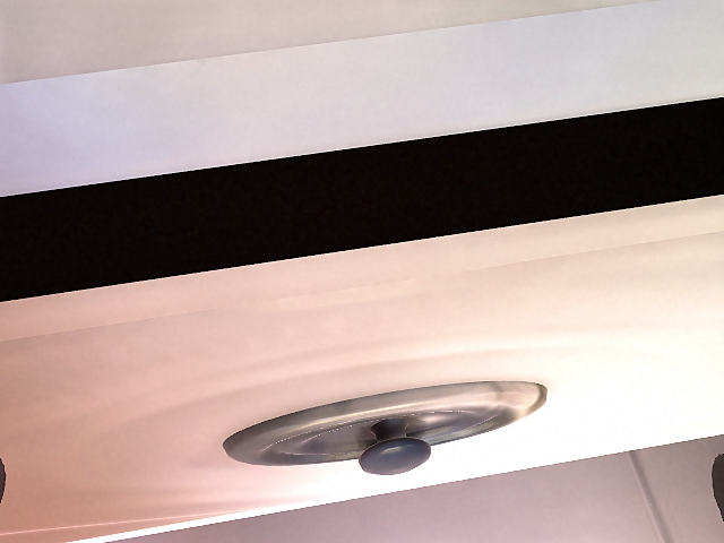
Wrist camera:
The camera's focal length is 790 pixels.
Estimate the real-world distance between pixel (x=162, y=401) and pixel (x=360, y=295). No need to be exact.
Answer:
3 inches
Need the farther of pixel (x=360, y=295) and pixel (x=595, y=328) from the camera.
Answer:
Pixel (x=595, y=328)
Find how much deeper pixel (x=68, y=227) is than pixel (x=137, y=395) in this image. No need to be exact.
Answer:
8 inches
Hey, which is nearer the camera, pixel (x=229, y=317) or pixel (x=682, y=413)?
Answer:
Pixel (x=229, y=317)
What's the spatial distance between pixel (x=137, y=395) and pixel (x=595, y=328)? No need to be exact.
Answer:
6 inches
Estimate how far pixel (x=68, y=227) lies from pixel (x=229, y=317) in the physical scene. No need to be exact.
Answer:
10 inches
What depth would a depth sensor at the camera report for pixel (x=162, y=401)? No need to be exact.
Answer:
10 inches
